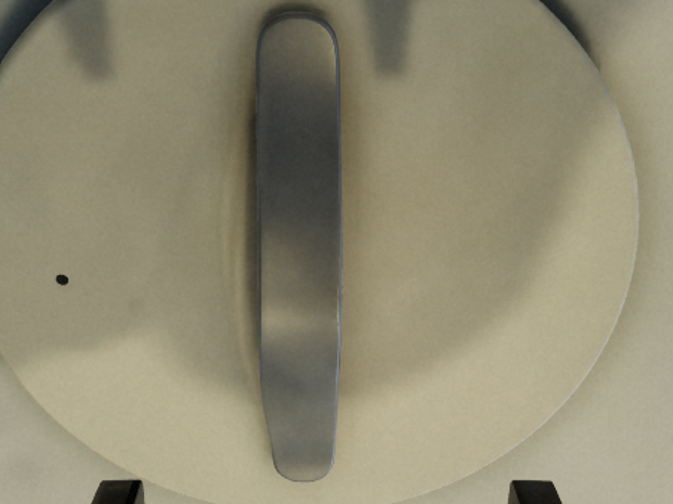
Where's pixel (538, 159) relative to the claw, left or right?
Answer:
Right.
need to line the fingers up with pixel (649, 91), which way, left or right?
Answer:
Right.
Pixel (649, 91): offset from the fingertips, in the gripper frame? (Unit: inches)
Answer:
Right by 3.7 in, up by 2.0 in, forward by 4.6 in.
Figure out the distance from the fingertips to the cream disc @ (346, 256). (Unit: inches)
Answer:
About 4.0 in.
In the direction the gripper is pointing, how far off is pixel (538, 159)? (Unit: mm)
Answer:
About 99 mm.
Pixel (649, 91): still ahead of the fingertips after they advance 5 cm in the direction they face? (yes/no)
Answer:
Yes.
